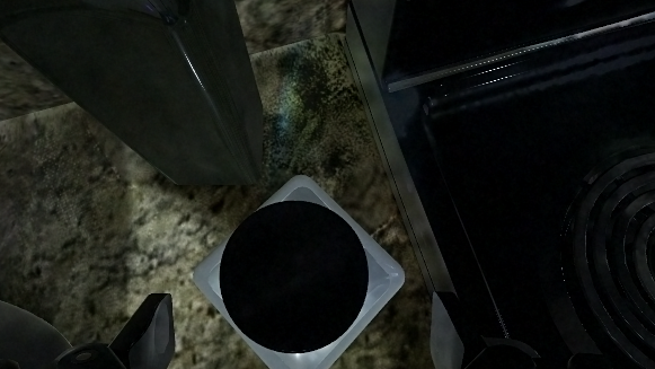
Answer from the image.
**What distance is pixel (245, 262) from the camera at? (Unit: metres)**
0.164

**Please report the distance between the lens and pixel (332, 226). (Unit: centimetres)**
16.8

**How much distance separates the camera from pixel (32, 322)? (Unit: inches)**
10.3

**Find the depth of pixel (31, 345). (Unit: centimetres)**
24.0

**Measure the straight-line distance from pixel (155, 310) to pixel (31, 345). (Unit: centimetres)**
16.2

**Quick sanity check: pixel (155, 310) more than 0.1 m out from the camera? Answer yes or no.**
yes

